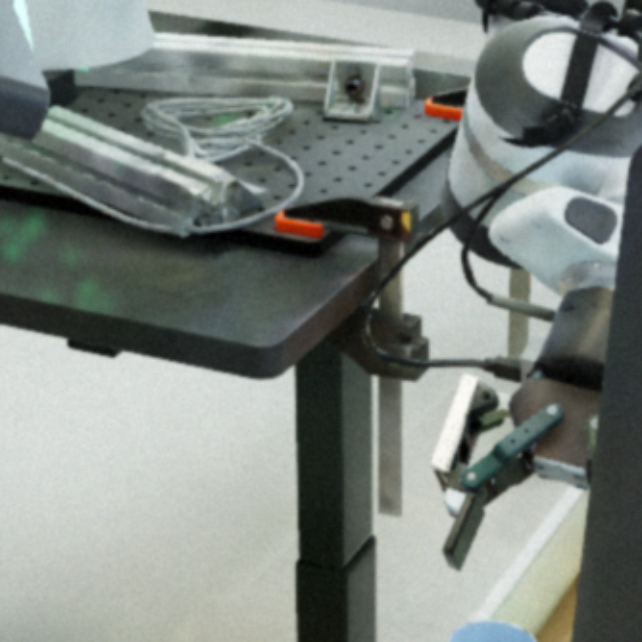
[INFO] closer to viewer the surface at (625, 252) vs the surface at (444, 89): surface at (625, 252)
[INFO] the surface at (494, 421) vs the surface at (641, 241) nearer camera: surface at (641, 241)
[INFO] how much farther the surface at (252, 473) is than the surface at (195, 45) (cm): 89.9
